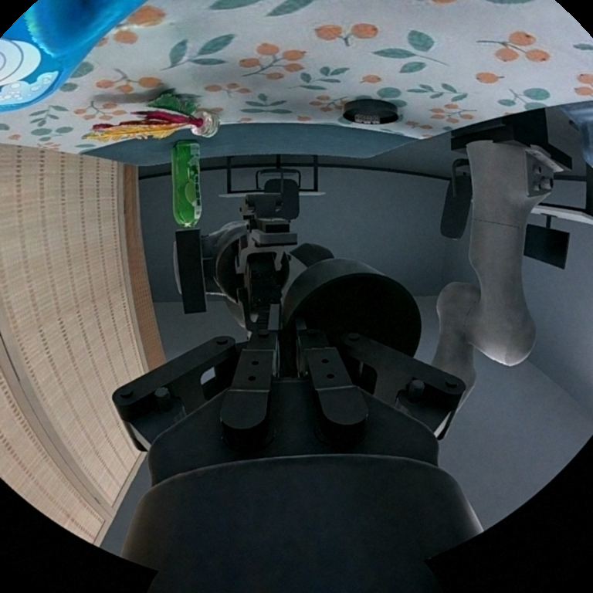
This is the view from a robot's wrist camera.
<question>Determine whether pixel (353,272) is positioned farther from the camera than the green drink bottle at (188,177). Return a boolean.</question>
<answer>False</answer>
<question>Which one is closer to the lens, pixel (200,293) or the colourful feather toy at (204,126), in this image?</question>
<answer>Pixel (200,293)</answer>
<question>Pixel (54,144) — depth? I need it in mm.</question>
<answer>278 mm</answer>
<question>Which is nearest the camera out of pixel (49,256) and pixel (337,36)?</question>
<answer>Pixel (337,36)</answer>
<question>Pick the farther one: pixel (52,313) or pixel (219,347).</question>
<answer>Pixel (52,313)</answer>
